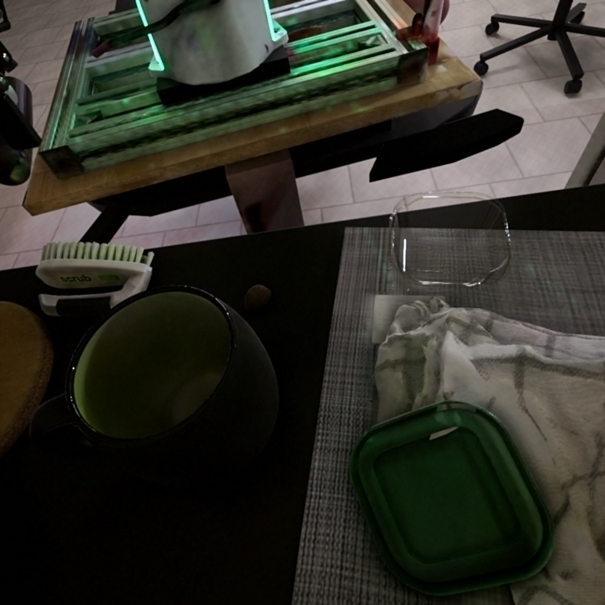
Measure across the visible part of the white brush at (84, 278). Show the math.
True span ≈ 10.5 cm
Edges: (40, 278), (149, 280)
Span in the image = √((149 − 40)² + (280 − 278)²) = 109 px
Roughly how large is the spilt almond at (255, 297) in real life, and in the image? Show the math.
True span ≈ 2.2 cm
Edges: (244, 297), (270, 297)
Span in the image = 270 − 244 = 26 px
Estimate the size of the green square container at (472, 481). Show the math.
True span ≈ 9.1 cm
Edges: (371, 533), (529, 470)
Span in the image = √((529 − 371)² + (533 − 470)²) = 170 px
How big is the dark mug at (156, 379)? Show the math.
True span ≈ 11.2 cm
Edges: (72, 356), (277, 414)
Span in the image = √((277 − 72)² + (414 − 356)²) = 213 px
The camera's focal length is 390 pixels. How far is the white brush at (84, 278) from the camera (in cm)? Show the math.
Distance from the camera = focal length × true span ÷ span in the image = 390 × 10.5 ÷ 109 = 37.6 cm
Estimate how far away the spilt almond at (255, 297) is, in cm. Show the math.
Distance from the camera = focal length × true span ÷ span in the image = 390 × 2.2 ÷ 26 = 33.0 cm
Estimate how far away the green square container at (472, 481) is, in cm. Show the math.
Distance from the camera = focal length × true span ÷ span in the image = 390 × 9.1 ÷ 170 = 20.9 cm
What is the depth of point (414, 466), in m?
0.216
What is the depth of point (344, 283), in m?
0.332
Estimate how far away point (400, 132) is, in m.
0.674
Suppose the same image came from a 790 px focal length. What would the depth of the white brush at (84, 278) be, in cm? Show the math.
Distance from the camera = focal length × true span ÷ span in the image = 790 × 10.5 ÷ 109 = 76.1 cm
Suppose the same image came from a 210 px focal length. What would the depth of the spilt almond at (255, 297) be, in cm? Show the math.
Distance from the camera = focal length × true span ÷ span in the image = 210 × 2.2 ÷ 26 = 17.8 cm
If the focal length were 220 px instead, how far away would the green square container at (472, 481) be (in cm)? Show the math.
Distance from the camera = focal length × true span ÷ span in the image = 220 × 9.1 ÷ 170 = 11.8 cm
